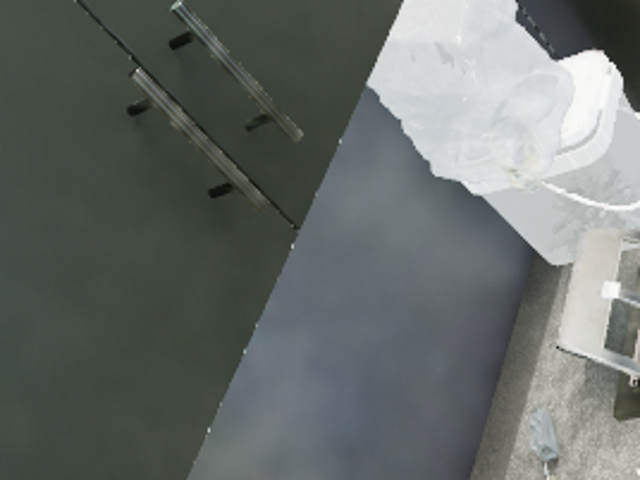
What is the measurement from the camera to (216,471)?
1.304m

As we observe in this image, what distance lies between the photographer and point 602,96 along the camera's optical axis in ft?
5.333

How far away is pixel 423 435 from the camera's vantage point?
1.586 meters

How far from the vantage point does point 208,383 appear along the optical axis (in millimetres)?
898

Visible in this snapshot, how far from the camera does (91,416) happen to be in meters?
0.813

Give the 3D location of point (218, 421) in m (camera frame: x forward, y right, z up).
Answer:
(1.322, -0.116, -0.206)

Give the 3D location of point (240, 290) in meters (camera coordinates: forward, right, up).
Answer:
(0.943, -0.065, -0.041)

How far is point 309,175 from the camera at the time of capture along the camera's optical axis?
1.034 m

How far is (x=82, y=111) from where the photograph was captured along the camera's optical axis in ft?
2.825

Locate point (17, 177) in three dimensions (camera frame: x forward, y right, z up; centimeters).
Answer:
(80.7, -21.2, 4.4)

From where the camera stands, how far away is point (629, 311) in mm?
1664

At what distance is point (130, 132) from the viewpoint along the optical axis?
2.924 ft
